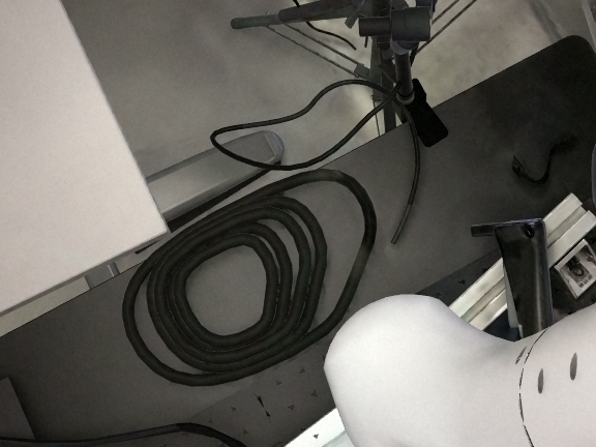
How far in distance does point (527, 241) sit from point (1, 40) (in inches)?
24.08

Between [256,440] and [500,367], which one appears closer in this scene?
[500,367]

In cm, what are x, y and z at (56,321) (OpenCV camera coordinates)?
(-24.0, 9.7, 133.5)

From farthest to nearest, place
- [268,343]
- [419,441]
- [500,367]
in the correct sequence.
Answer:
[268,343]
[419,441]
[500,367]

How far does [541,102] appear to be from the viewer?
52.76 inches

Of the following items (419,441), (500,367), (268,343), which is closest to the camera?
(500,367)

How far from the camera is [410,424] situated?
0.830m

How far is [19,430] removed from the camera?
1299mm

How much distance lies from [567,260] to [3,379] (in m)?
0.555

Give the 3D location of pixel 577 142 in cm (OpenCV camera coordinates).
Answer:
(27.8, -8.1, 133.2)

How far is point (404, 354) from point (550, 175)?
52.1 centimetres

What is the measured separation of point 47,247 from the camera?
4.601 ft

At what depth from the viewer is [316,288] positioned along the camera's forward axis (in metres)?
1.306

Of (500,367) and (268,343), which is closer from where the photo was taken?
(500,367)

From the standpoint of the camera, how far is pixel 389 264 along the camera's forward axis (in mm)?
1325

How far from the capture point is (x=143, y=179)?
141.0 centimetres

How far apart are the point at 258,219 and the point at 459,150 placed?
213mm

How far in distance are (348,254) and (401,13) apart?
292 mm

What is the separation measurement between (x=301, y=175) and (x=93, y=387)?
0.293 meters

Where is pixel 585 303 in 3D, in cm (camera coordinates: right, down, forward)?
(27.8, 7.8, 129.6)

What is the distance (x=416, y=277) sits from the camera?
1.321 meters

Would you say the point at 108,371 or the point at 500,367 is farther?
the point at 108,371

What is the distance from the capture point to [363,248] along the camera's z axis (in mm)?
1316
